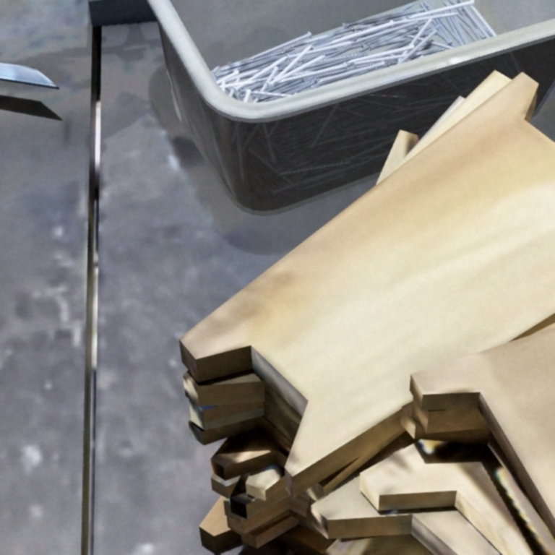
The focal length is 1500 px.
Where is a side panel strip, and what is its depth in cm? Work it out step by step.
Position in the image: (264, 454)
Edge pixels: (211, 460), (279, 445)
Size in pixels = √((279 - 211)² + (460 - 445)²) = 70 px
Real size ≈ 2.2 cm
Depth = focal length × real size / size in pixels = 1500 × 2.2 / 70 = 47.1 cm
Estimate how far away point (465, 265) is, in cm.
45.1
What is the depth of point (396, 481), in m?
0.414
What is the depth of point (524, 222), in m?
0.461
